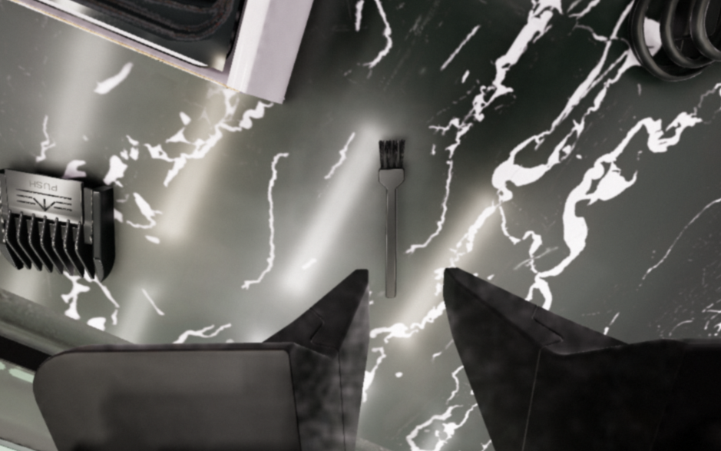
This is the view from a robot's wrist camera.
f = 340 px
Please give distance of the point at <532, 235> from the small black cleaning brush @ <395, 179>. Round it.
about 0.08 metres
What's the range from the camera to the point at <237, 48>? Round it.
about 0.09 metres
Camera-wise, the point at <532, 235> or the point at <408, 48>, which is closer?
the point at <408, 48>
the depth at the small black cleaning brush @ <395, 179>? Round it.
about 0.16 metres
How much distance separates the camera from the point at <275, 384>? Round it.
about 0.04 metres
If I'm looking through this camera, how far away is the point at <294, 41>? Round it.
about 0.13 metres
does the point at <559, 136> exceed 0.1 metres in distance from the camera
yep
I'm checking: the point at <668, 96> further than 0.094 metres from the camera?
yep
